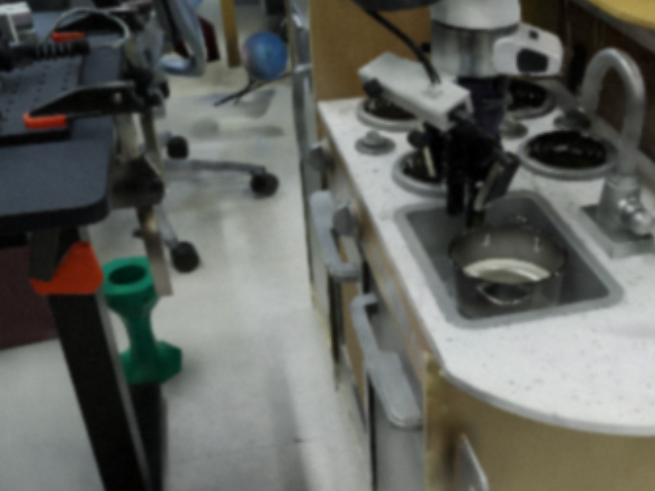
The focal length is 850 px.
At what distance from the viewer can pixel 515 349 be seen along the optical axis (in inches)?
29.59

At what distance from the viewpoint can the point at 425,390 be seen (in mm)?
793

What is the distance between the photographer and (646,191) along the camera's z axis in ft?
3.27

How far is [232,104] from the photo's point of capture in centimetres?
284.0

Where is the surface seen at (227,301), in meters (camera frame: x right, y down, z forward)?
(-0.212, 0.122, 1.859)

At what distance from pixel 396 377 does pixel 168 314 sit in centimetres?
98.7

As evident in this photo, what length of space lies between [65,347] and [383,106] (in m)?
0.54

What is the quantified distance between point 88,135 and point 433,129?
35.2cm

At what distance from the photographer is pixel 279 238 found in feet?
6.81

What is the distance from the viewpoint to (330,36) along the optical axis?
124.2 cm

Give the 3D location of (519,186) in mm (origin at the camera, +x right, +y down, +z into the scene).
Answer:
(237, -73, 1026)

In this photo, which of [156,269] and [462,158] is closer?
[462,158]

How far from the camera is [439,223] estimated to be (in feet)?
3.26

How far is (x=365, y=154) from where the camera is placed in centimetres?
112.3

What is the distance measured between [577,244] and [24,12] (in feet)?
2.28
